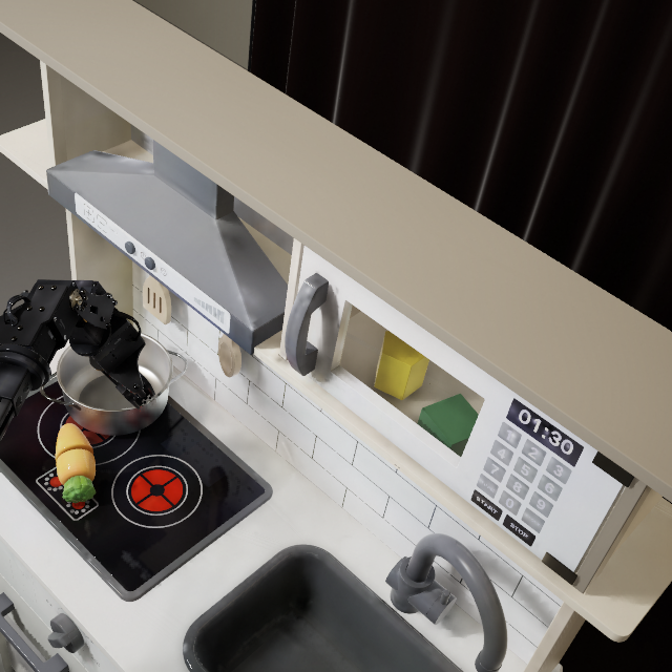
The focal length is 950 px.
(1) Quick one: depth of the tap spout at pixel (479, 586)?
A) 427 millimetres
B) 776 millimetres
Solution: B)
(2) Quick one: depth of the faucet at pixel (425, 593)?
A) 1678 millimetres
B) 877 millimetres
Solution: B)
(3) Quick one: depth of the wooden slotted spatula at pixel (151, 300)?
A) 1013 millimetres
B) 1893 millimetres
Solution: A)
